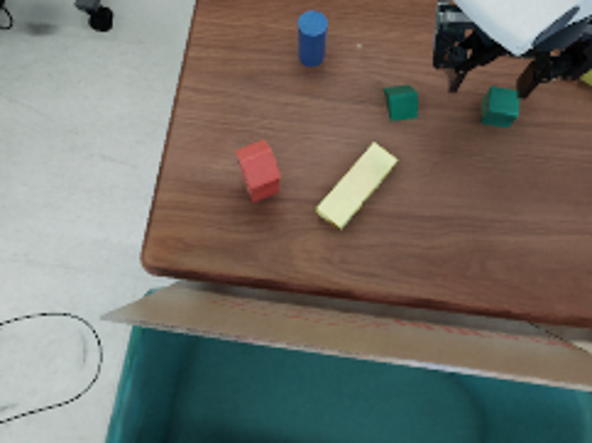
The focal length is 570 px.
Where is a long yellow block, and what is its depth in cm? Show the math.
Location: (336, 211)
Endpoints: (328, 220), (385, 151)
Size in the image = √((385 - 328)² + (220 - 151)²) = 89 px
Physical size ≈ 9.0 cm
Depth = focal length × physical size / size in the image = 570 × 9.0 / 89 = 57.6 cm
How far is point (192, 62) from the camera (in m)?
0.620
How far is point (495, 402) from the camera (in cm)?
57.6
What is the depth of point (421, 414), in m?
0.604
